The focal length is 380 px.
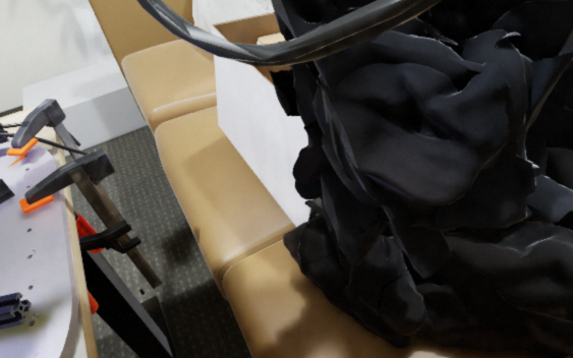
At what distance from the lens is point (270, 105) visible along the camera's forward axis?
25.57 inches

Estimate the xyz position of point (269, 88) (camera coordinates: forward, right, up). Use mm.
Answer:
(632, -28, 152)

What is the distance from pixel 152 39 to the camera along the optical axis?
1.556 meters

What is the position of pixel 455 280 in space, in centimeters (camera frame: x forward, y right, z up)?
(50.5, 23.0, -13.7)

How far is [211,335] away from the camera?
3.606 ft

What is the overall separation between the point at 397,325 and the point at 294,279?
21.5cm

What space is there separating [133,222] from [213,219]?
78.7cm

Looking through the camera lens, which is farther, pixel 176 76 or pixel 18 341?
pixel 176 76

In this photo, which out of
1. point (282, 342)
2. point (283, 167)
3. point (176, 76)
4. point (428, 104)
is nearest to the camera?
point (428, 104)

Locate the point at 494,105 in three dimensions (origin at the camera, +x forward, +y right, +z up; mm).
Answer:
(172, 97, 34)

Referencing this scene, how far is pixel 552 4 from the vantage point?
0.564 feet

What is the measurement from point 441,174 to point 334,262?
42.8cm

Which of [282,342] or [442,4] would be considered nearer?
[442,4]

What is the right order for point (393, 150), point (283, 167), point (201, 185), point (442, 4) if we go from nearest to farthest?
point (393, 150) < point (442, 4) < point (283, 167) < point (201, 185)

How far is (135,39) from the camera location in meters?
1.528

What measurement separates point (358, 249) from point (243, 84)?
50.9 centimetres

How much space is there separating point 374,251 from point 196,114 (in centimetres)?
76.7

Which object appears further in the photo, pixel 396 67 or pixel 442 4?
pixel 442 4

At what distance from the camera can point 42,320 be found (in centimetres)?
32.7

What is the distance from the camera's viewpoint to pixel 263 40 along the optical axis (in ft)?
2.727

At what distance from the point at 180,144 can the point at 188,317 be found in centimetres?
53.0

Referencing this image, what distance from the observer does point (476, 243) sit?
484 millimetres

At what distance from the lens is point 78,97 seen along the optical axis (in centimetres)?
177.3
